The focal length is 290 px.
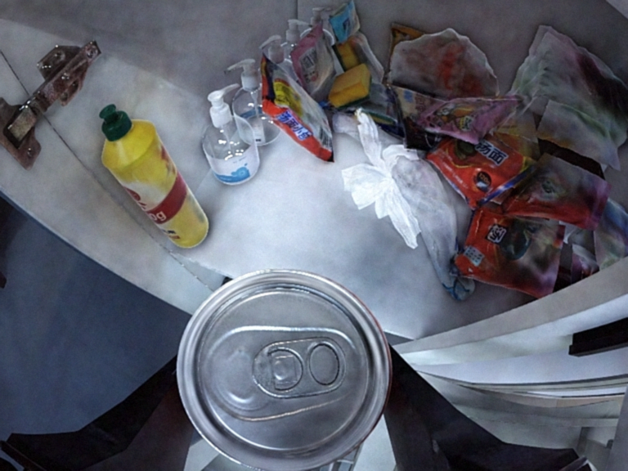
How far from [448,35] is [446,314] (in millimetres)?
495

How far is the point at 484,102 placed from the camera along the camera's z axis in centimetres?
35.9

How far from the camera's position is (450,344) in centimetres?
24.0

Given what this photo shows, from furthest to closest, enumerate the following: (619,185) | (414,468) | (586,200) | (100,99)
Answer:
1. (619,185)
2. (586,200)
3. (100,99)
4. (414,468)

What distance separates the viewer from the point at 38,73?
0.396ft

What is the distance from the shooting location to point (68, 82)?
0.471ft

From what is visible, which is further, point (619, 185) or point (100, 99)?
point (619, 185)

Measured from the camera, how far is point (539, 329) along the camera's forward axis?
13.3 centimetres

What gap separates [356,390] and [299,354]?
1.8 centimetres

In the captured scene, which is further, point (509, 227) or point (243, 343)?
point (509, 227)

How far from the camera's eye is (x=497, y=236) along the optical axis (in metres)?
0.343

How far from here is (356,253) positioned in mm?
393

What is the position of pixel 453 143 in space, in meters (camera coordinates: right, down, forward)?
(0.217, -0.143, 0.393)

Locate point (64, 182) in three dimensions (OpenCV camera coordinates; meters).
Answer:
(-0.220, -0.047, 0.181)

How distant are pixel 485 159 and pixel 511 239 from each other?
11.8 cm

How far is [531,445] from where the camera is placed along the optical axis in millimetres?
330
